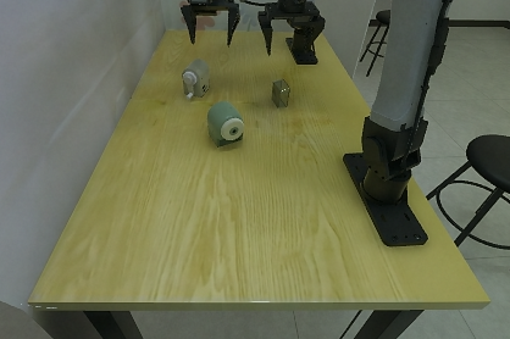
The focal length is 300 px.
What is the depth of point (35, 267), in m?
0.395
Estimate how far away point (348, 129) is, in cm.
68.4
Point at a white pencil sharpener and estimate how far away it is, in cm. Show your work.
Position in the image: (197, 78)
Opposite edges: (194, 59), (198, 97)
Size in the image = √((198 - 194)² + (97 - 59)²) = 38 px
Actual size ≈ 9.4 cm
Depth = focal length · actual size / size in the image = 300 · 9.4 / 38 = 74.2 cm
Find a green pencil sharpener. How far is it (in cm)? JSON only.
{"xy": [223, 117], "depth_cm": 58.0}
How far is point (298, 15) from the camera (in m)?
0.589
